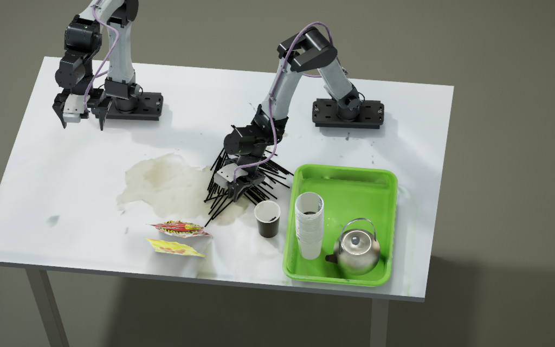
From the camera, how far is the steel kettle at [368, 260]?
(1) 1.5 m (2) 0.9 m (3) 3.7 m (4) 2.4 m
(3) 3.7 m
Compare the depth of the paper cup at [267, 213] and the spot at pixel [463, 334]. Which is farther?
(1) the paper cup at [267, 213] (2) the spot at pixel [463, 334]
(2) the spot at pixel [463, 334]
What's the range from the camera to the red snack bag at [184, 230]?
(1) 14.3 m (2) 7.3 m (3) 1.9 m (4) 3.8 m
(4) 3.8 m
